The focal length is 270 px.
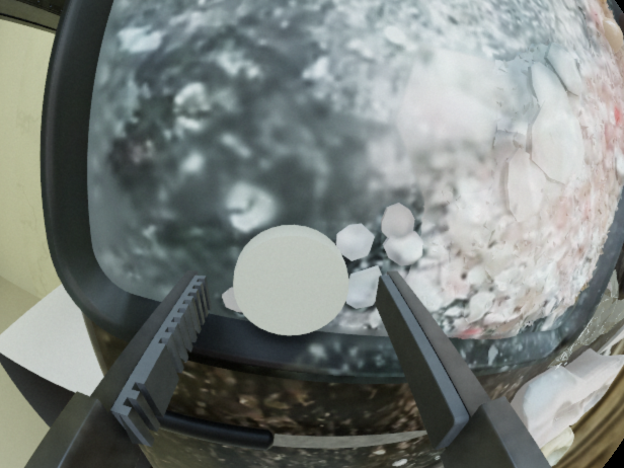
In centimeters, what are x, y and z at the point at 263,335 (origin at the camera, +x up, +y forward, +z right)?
(-4.1, 10.1, -1.9)

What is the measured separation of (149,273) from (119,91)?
0.233 ft

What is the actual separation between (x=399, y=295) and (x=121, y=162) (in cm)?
10.3

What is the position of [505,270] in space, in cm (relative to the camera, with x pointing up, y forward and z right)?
(-1.7, 9.7, 8.6)

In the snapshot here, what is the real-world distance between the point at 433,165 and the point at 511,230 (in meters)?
0.047

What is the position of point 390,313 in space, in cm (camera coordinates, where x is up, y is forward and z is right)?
(-2.2, 7.1, 2.2)

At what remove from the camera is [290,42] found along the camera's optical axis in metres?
0.069

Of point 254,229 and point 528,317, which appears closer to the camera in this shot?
point 254,229

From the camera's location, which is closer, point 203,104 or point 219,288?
point 203,104

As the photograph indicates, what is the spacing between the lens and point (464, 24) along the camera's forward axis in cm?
6.7

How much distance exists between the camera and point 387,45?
7.0 cm

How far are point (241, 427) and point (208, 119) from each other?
17.1cm

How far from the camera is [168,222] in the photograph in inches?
3.40

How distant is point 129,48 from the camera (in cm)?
6.3

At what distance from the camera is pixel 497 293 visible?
0.332 feet

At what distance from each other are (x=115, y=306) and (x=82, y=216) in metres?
0.041

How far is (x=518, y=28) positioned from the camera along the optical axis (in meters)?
0.066

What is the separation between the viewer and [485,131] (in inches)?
3.19

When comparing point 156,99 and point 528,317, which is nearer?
point 156,99

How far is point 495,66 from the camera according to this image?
7.2 cm

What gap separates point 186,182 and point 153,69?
43mm
